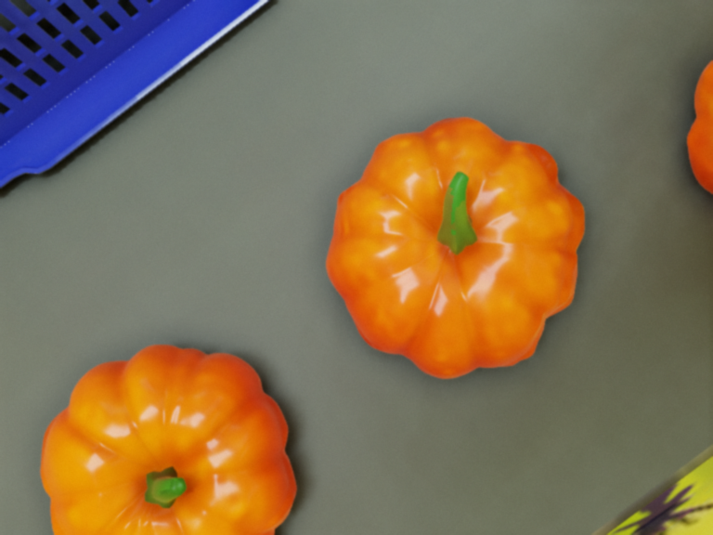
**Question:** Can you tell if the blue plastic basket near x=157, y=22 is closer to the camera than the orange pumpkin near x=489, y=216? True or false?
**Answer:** false

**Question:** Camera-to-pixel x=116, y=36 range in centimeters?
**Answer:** approx. 34.0 centimetres

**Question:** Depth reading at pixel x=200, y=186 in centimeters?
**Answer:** approx. 34.9 centimetres

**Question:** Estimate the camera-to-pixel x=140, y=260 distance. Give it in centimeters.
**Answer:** approx. 34.9 centimetres

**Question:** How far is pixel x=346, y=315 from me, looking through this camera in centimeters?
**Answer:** approx. 34.5 centimetres

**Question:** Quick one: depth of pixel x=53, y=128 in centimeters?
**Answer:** approx. 34.7 centimetres

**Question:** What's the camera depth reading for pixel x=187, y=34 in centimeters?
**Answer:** approx. 34.8 centimetres

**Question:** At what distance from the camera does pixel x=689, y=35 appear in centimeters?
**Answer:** approx. 34.4 centimetres

